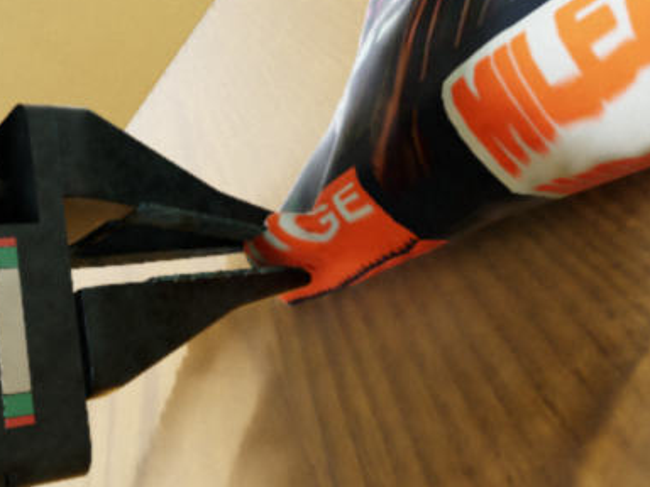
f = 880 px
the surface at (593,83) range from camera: 139 mm
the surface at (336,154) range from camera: 210 mm
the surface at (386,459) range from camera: 174 mm
